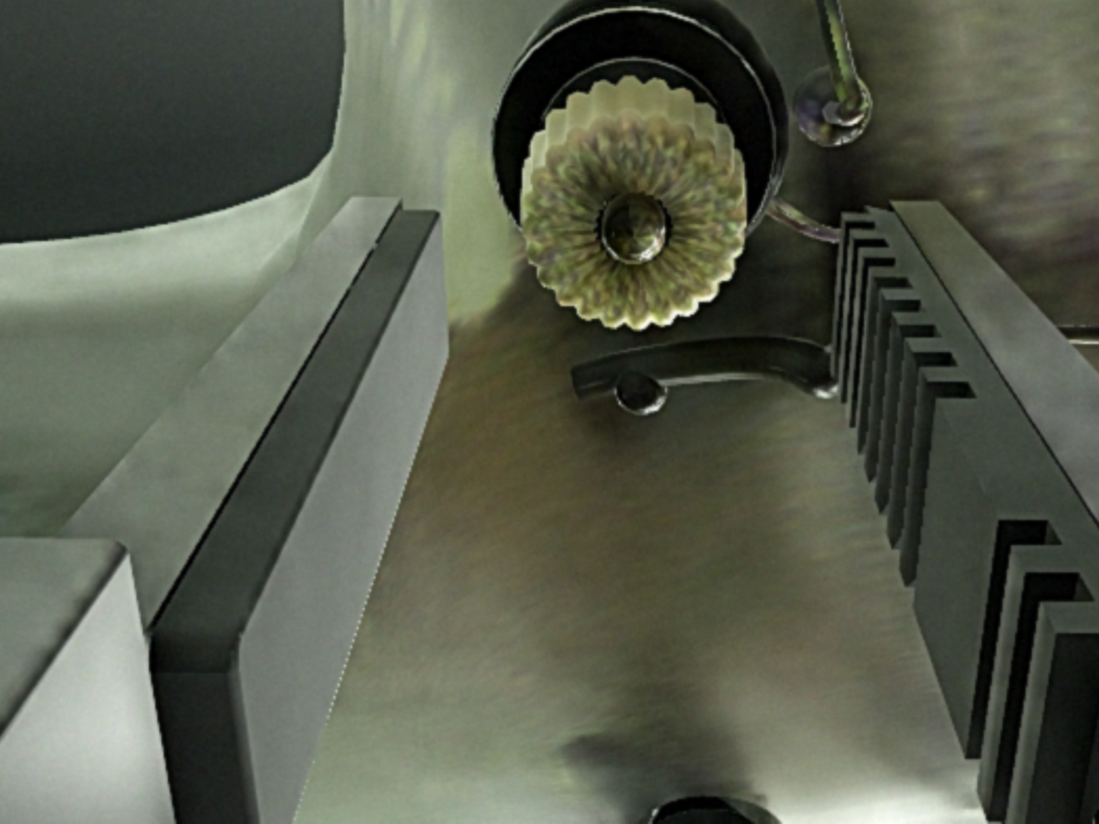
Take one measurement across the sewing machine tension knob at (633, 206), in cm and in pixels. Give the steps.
Physical span ≈ 1.9 cm
Edges: (633, 76), (633, 328)
Span in the image = 328 - 76 = 252 px
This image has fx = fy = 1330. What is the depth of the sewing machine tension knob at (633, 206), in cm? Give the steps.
Distance from the camera = focal length · physical span / span in the image = 1330 · 1.9 / 252 = 10.0 cm
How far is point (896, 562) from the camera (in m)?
0.137
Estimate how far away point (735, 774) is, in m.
0.151
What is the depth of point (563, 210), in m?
0.098
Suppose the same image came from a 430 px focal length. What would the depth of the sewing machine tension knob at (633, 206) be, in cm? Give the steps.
Distance from the camera = focal length · physical span / span in the image = 430 · 1.9 / 252 = 3.2 cm
